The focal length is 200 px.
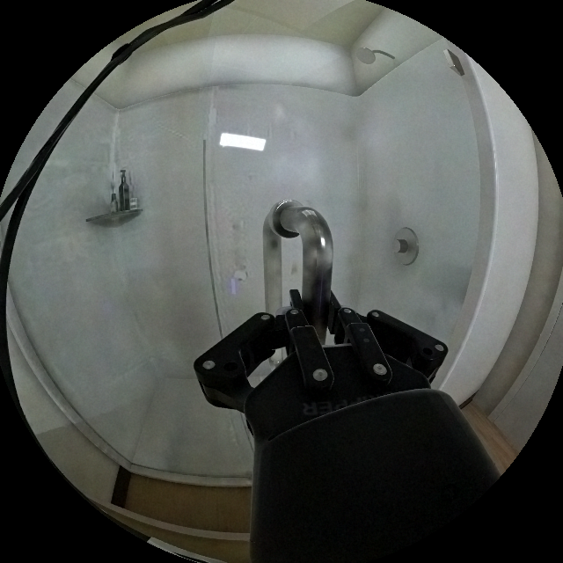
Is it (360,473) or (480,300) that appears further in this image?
(480,300)

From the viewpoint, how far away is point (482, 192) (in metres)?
0.348

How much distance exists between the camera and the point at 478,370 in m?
0.637

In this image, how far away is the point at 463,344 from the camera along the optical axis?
0.473 metres

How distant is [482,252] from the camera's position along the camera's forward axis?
39.3 centimetres

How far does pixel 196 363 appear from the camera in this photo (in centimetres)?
7.8

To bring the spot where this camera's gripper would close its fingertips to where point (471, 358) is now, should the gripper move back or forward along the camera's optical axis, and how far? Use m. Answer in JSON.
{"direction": "forward", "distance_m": 0.364}

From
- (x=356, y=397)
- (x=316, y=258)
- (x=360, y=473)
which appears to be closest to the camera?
(x=360, y=473)

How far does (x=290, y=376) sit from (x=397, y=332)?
0.231 feet

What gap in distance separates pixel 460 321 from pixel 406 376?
704 mm

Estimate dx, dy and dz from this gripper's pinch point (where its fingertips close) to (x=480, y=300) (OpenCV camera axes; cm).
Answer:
(60.1, 4.4, 24.1)

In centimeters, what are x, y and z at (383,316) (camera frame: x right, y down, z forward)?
(6.6, 2.3, 11.9)

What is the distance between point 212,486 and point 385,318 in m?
1.192

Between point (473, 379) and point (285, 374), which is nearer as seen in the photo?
point (285, 374)

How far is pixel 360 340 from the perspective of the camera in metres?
0.089

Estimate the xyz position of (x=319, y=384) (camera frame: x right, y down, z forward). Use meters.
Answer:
(0.014, 0.037, 0.066)

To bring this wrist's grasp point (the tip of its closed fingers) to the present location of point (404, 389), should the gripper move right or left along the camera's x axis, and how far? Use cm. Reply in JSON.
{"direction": "right", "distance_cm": 2.6}

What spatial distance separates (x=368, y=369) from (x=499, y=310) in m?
0.971

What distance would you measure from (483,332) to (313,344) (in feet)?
2.919

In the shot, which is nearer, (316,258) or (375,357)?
(375,357)

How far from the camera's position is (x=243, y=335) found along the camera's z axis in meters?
0.101

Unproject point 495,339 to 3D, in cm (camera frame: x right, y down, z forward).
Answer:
(107.7, 29.0, 57.3)

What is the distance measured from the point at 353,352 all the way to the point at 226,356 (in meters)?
0.060

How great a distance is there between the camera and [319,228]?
0.124 metres

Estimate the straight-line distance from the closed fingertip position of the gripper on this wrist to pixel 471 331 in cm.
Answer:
70.1

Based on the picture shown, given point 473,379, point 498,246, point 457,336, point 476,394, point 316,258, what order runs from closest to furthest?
point 316,258 → point 498,246 → point 457,336 → point 473,379 → point 476,394

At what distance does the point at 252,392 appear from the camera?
0.070 m
